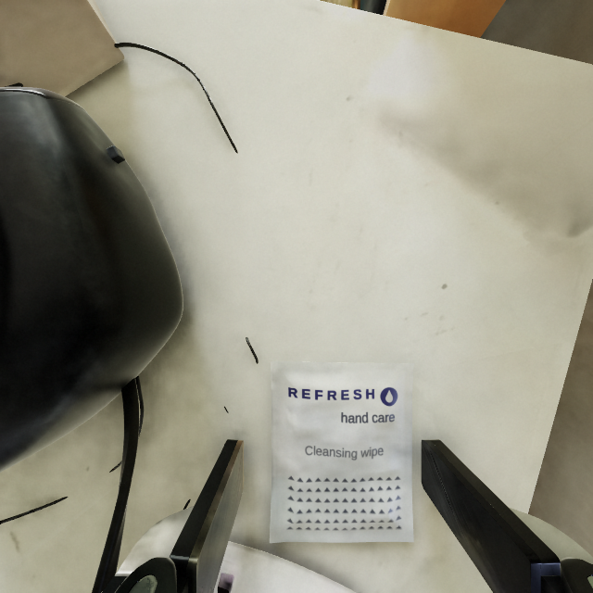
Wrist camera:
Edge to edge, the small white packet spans 2.6 inches.
